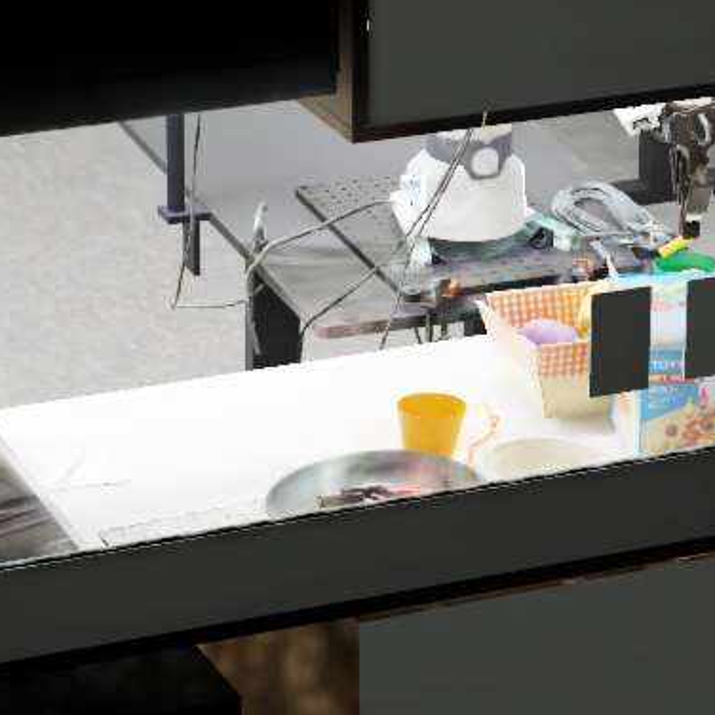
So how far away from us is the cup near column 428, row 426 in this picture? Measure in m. Maybe 4.22 meters.
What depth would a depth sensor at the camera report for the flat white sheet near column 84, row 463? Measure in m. 4.29 meters or so.
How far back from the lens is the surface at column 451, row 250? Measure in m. Roughly 5.13 meters from the viewpoint.
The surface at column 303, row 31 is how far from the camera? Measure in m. The camera is 3.73 meters from the surface at column 303, row 31.
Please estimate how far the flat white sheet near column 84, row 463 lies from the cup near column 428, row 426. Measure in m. Best guess: 0.40 meters.
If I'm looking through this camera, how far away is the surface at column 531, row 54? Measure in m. Roughly 3.83 meters from the viewpoint.
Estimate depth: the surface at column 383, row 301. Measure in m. Maybe 4.99 meters.
